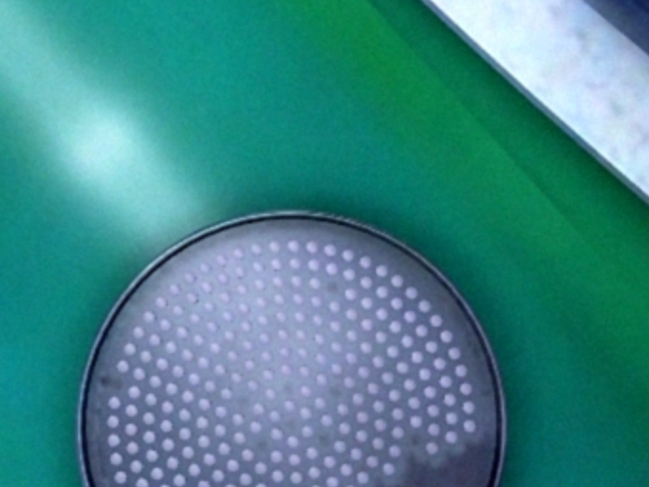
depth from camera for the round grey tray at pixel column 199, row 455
186 millimeters
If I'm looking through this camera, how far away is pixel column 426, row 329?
191 millimeters
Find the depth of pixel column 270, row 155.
198 millimeters
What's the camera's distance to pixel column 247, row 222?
190 millimeters
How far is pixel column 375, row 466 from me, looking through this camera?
188 millimeters
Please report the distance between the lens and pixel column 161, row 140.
197 millimeters
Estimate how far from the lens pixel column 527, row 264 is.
200 millimeters
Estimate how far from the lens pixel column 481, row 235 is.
200 millimeters
